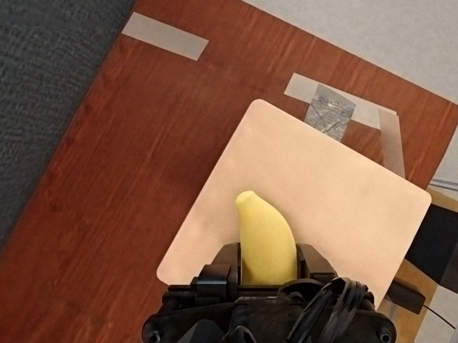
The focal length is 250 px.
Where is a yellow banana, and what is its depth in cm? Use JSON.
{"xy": [276, 257], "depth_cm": 13.8}
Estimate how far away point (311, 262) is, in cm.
13.4
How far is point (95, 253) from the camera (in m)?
0.278
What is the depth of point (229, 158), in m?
0.186
